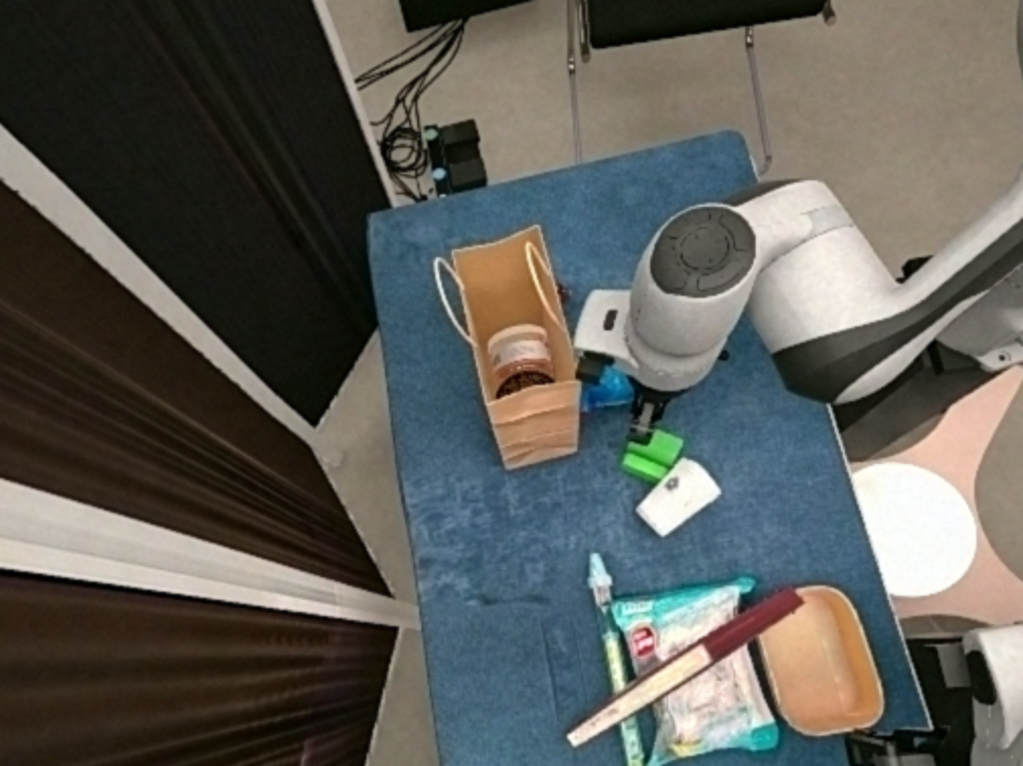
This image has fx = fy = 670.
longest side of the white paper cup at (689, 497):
9.7 cm.
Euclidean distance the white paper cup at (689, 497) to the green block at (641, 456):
8.9 cm.
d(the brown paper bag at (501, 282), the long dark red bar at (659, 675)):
53.3 cm.
